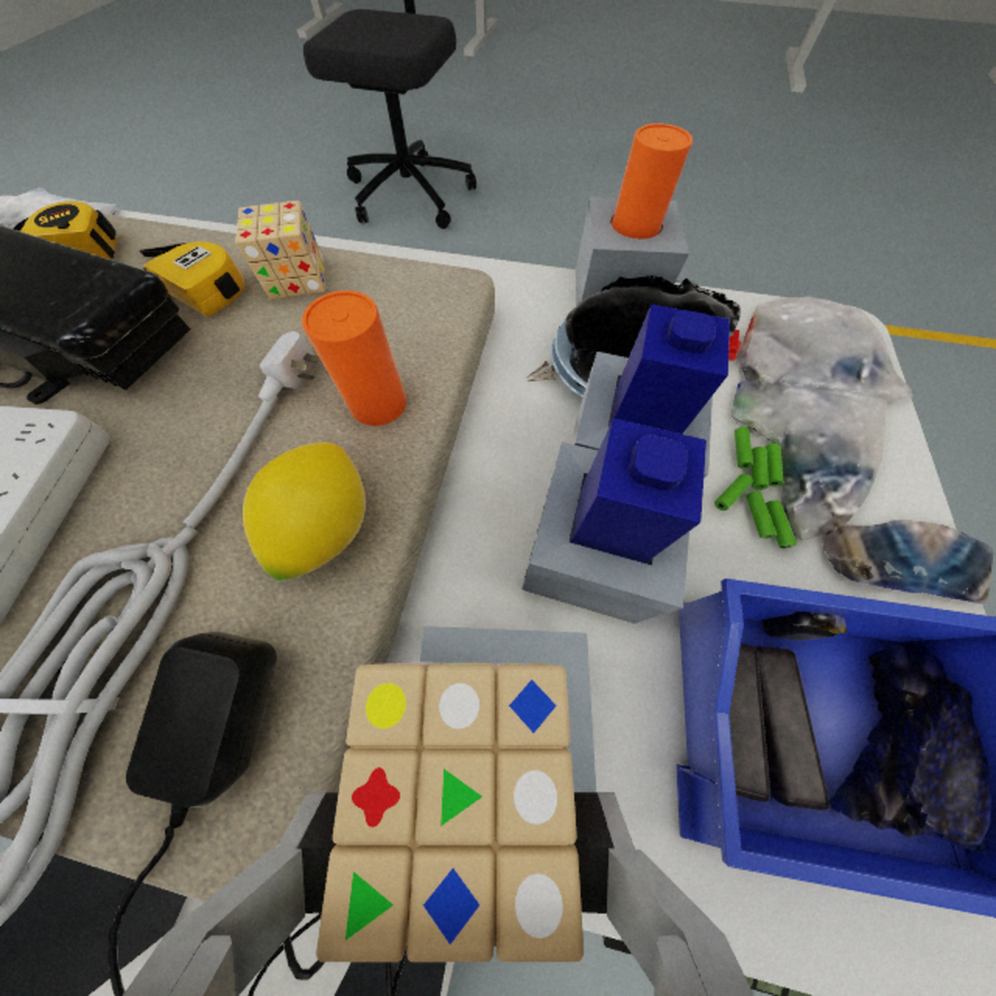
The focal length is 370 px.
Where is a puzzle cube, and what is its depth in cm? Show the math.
Location: (433, 825)
Edges: (336, 812), (575, 812)
Apparent size = 575 - 336 = 239 px
Real size ≈ 5.6 cm
Distance from the camera = focal length * real size / apparent size = 370 * 5.6 / 239 = 8.7 cm
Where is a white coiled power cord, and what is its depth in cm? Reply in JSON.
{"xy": [53, 792], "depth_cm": 19.1}
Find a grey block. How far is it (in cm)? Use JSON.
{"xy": [649, 587], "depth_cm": 21.6}
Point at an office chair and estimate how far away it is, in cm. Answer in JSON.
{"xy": [405, 66], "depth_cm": 126.1}
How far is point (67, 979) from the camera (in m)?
0.503
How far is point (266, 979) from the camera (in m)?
0.655
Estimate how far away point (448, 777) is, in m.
0.089
